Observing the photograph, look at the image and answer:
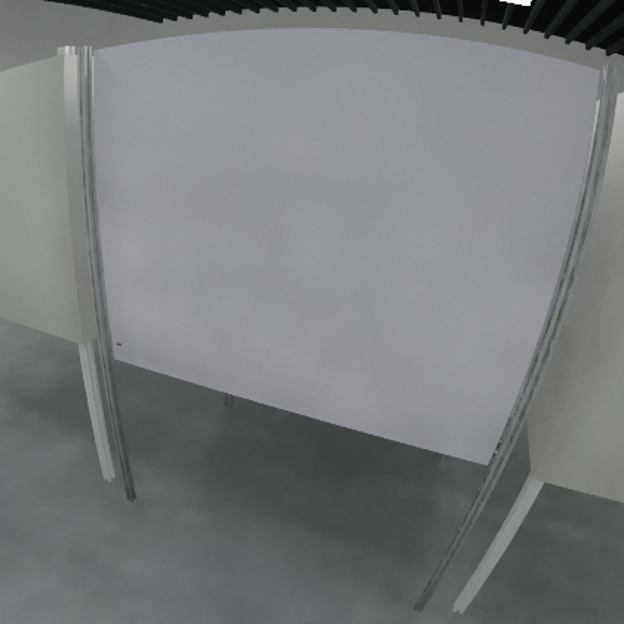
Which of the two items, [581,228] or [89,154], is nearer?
[581,228]

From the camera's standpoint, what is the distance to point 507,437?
1.049m

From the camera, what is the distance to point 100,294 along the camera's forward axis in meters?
1.323

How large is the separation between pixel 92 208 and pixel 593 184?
128.6 centimetres

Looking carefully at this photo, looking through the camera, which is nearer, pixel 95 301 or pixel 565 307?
pixel 565 307

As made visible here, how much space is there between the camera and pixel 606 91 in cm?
72.8

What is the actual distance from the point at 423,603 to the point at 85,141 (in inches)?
71.79

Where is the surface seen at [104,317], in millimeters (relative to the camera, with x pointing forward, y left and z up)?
(1371, 662, -9)

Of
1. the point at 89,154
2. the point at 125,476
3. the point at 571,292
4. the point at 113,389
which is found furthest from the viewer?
the point at 125,476

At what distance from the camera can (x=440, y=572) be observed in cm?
127.5

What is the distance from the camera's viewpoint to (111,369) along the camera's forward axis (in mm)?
1444

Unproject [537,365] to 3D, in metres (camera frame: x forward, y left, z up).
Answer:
(0.968, -0.519, -0.109)

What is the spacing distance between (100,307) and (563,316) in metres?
1.285

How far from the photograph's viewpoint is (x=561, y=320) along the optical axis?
91.8 centimetres

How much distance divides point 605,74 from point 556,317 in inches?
20.88

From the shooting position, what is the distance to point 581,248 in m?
0.860

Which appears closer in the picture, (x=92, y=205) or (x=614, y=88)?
(x=614, y=88)

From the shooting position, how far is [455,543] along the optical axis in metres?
1.206

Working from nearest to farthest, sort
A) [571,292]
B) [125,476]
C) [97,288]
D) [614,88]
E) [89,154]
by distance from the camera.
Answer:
[614,88], [571,292], [89,154], [97,288], [125,476]

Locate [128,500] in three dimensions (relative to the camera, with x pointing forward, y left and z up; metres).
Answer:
(1.687, 0.756, -0.776)

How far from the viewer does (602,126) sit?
757 mm

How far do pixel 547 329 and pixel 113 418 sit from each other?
1416 mm

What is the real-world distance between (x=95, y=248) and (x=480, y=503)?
1.342 m
